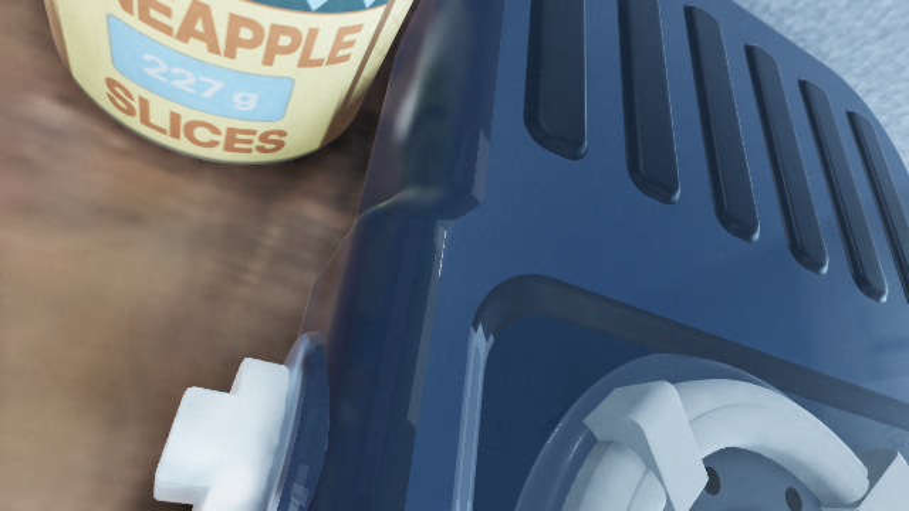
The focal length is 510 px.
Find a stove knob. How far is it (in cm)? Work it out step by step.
Location: (210, 454)
Endpoints: (174, 421), (276, 448)
Apparent span = √((276 − 174)² + (448 − 421)²) = 106 px
Actual span ≈ 1.2 cm
Depth = focal length × actual span ÷ apparent span = 510 × 1.2 ÷ 106 = 5.8 cm
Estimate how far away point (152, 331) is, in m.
0.087
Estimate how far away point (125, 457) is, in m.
0.079
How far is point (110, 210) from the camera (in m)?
0.092
